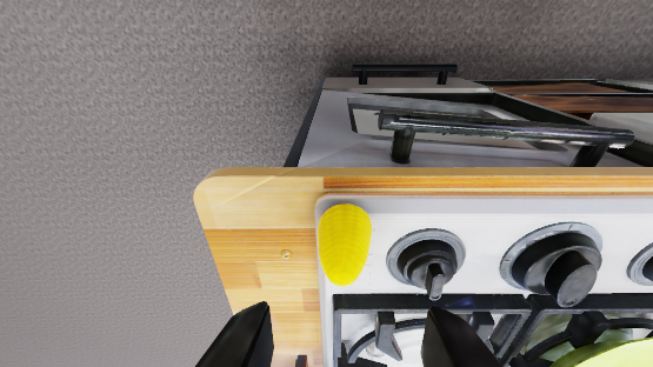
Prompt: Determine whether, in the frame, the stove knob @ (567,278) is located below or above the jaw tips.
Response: Above.

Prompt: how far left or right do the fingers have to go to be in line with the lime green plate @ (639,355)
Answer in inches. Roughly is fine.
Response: right by 8

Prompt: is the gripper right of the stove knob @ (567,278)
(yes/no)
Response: No.

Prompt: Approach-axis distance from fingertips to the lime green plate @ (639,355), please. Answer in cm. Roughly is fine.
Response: 6

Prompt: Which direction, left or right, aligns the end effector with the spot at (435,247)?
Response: right

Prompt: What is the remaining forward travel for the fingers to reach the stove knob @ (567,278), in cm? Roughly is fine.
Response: 4

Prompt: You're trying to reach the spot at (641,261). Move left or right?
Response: right

